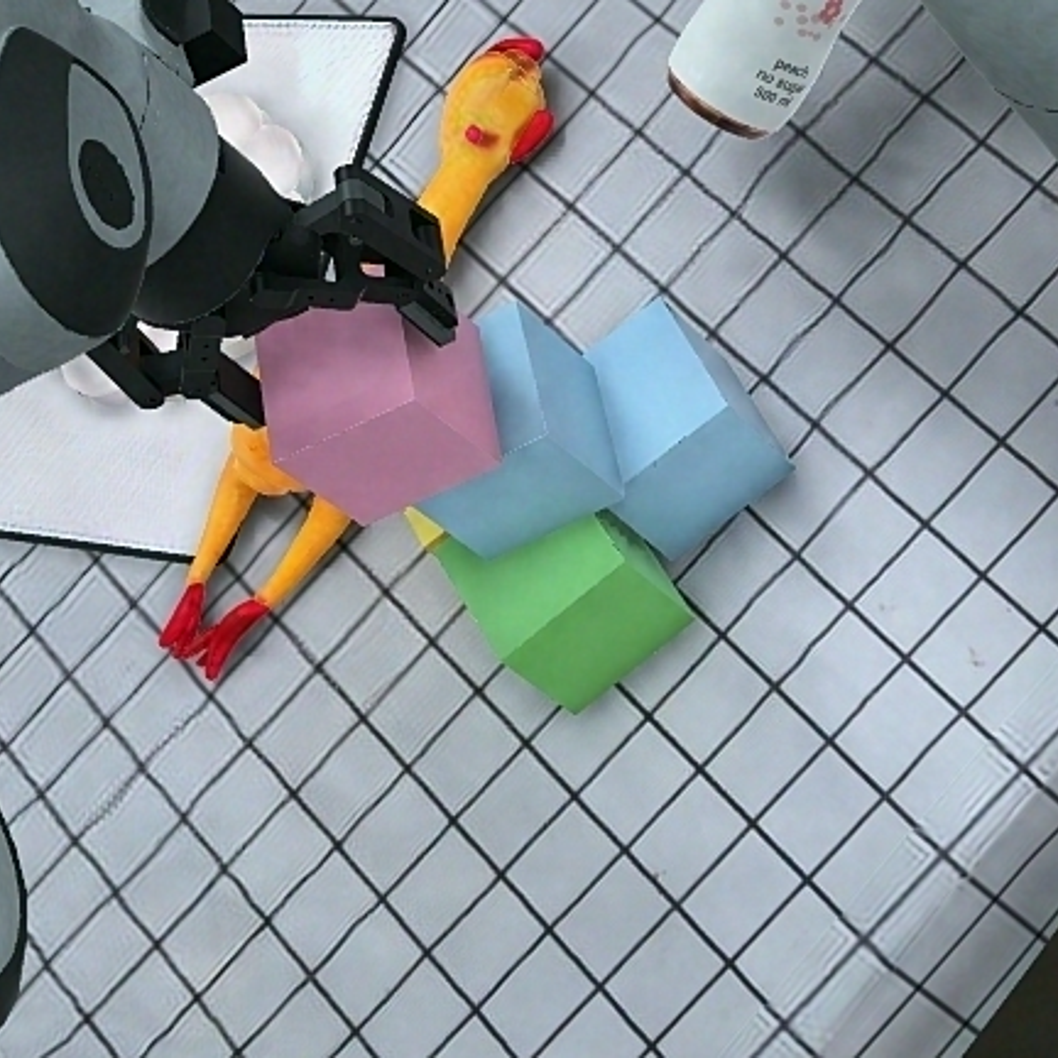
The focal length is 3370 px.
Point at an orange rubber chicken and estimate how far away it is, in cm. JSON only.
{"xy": [505, 128], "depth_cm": 163.8}
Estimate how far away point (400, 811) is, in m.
1.548
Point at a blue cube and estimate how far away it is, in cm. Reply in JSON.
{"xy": [716, 461], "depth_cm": 148.2}
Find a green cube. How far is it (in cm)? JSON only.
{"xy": [564, 603], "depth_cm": 145.8}
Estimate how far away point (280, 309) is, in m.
1.344
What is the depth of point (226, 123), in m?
1.761
